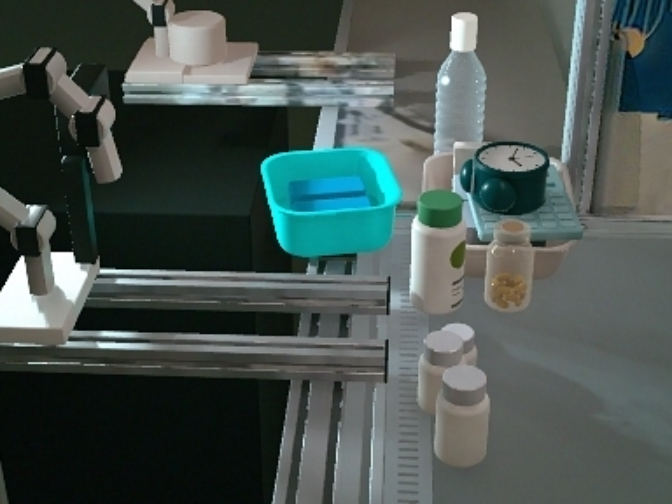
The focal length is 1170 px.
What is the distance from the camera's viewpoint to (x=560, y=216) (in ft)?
4.061

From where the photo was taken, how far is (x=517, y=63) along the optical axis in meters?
1.810

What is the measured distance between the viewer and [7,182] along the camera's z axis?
1744mm

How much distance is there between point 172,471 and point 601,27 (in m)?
1.023

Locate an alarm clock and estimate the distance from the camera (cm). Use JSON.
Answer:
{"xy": [513, 170], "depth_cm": 122.1}

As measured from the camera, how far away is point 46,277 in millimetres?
1125

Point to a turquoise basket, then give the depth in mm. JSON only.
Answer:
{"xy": [294, 165], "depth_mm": 1387}

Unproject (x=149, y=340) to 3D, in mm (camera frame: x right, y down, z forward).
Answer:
(-177, 84, 1108)

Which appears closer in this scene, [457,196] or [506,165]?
[457,196]

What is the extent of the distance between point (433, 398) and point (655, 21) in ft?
1.699

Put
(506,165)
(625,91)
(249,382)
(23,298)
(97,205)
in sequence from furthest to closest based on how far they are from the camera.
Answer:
(249,382)
(97,205)
(625,91)
(506,165)
(23,298)

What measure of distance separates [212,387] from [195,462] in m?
0.156

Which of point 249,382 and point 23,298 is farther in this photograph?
point 249,382

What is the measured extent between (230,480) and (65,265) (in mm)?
803

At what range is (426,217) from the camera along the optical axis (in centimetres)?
114.3

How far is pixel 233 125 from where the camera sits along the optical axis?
6.319ft

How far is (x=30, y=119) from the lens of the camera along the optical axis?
76.80 inches

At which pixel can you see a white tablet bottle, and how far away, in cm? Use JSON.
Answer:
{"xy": [469, 431], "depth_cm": 96.2}

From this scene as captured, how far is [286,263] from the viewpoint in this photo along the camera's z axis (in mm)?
2209

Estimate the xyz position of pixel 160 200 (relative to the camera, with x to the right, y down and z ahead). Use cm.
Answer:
(-25.5, -7.5, 169.1)
